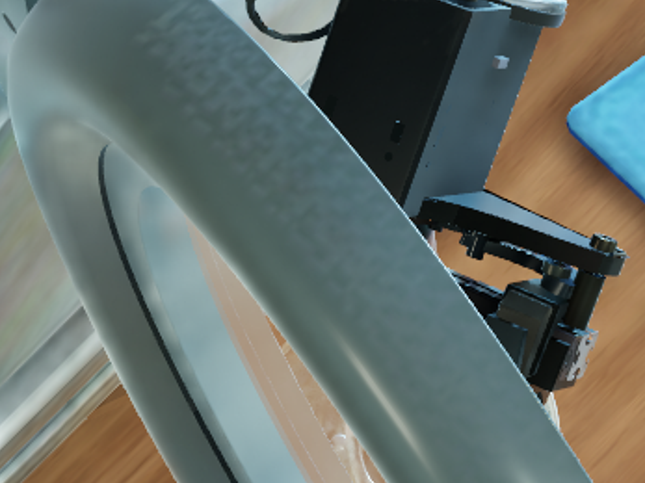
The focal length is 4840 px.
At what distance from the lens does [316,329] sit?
0.775m

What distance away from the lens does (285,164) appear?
785mm

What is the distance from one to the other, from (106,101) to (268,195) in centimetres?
4.8

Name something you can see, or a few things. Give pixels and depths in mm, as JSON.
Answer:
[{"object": "washing machine door", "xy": [318, 314], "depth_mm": 775}]

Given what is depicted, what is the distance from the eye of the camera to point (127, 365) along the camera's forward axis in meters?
0.967

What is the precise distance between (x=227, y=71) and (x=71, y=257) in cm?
15.4

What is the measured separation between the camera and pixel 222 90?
2.622 ft

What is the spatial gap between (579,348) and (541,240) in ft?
0.078

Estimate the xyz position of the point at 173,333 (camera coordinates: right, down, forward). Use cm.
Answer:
(-2.9, 1.8, 94.4)

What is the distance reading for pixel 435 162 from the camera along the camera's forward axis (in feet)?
3.217

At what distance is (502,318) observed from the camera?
0.992 meters

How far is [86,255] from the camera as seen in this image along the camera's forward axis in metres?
0.943

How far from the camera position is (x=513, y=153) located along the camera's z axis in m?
1.149

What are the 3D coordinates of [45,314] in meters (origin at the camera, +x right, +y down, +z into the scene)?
(-0.061, 0.016, 1.075)
